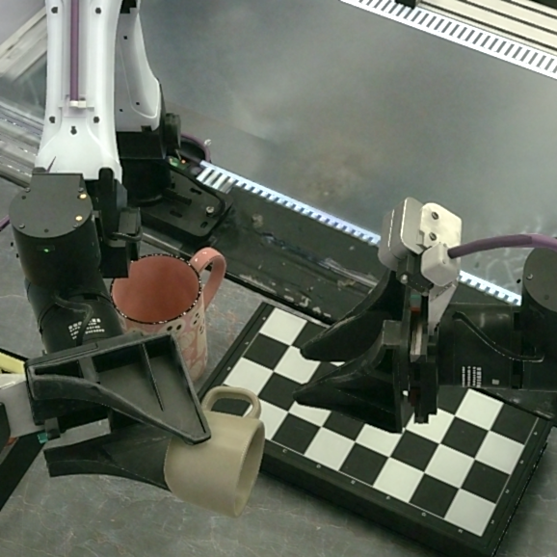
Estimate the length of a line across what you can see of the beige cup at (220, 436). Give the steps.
Physical size ≈ 8.5 cm
Opposite edges: (197, 506), (237, 387)
Apparent size = √((237 − 197)² + (506 − 387)²) = 126 px
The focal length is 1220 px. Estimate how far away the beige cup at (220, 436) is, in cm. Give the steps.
Distance = focal length × physical size ÷ apparent size = 1220 × 8.5 ÷ 126 = 82.3 cm
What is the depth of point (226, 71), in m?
1.519
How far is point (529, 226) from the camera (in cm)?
136.2
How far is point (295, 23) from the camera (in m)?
1.579
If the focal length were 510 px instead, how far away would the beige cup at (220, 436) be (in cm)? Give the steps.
Distance = focal length × physical size ÷ apparent size = 510 × 8.5 ÷ 126 = 34.4 cm
